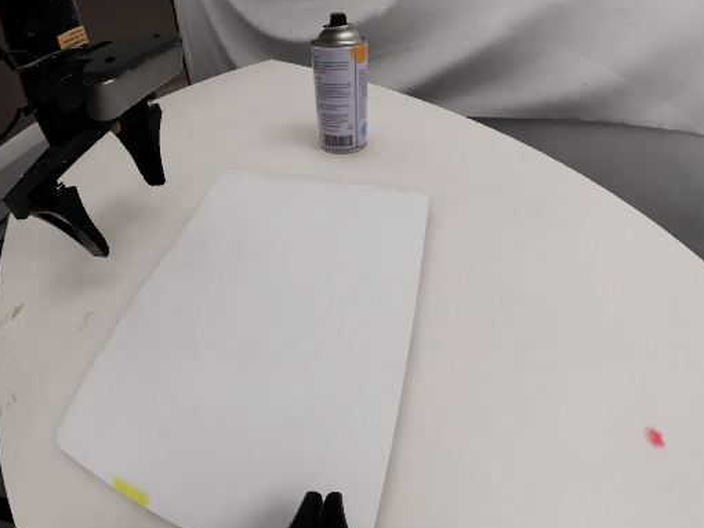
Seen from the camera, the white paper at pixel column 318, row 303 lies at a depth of 9.0 inches.
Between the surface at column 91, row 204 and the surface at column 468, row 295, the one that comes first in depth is the surface at column 468, row 295.
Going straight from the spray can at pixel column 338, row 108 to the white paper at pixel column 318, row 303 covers 8.8 inches.
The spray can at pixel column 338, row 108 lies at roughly 13.2 inches from the camera.
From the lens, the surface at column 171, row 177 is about 14.6 inches away.
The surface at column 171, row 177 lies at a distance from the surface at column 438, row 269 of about 13.2 inches.
